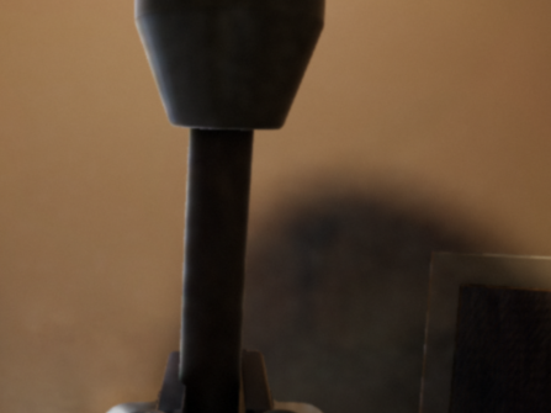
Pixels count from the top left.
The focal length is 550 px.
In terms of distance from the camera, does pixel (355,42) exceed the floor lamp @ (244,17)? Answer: Yes
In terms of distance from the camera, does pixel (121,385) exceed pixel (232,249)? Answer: Yes
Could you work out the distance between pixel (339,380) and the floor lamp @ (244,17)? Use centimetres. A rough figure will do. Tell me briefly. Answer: Best guess: 37 cm.
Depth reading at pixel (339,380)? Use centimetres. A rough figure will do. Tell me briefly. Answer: Roughly 44 cm from the viewpoint.
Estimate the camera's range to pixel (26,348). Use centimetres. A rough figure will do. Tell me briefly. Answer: It's 45 cm away.
